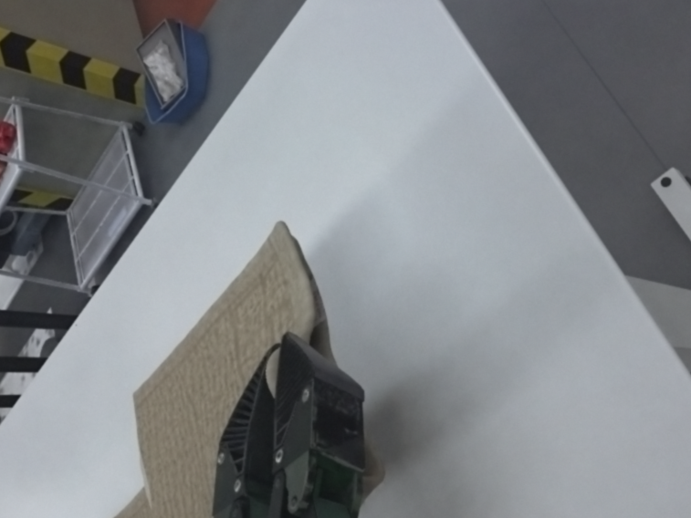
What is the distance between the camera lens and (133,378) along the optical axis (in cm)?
69.9

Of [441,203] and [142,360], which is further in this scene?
[142,360]

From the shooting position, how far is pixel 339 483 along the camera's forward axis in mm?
254

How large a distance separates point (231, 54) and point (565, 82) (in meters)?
1.229

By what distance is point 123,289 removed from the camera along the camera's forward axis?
0.740m

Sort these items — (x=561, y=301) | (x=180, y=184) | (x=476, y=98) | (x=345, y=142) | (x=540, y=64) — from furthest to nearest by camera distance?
(x=540, y=64), (x=180, y=184), (x=345, y=142), (x=476, y=98), (x=561, y=301)

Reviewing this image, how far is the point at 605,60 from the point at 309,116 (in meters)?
0.874

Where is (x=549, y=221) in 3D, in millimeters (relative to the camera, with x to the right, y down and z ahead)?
(112, -21, 372)

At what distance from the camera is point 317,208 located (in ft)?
1.698

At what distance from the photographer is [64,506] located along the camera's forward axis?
785 mm

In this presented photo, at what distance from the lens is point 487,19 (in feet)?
4.667

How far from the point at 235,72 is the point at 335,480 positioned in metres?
2.022

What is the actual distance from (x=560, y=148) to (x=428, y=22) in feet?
2.870

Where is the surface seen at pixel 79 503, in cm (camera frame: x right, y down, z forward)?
(-29.8, 27.5, 75.6)

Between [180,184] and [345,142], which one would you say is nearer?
[345,142]

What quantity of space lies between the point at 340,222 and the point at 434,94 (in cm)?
11.5

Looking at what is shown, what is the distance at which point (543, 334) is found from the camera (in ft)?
1.205

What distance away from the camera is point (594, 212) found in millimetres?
1194

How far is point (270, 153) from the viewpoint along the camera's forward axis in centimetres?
57.0

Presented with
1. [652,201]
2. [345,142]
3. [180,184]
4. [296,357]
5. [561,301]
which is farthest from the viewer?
[652,201]

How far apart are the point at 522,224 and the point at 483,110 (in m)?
0.079

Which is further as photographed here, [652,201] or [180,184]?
[652,201]

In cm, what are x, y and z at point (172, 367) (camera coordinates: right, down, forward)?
(-11.4, 7.1, 44.5)
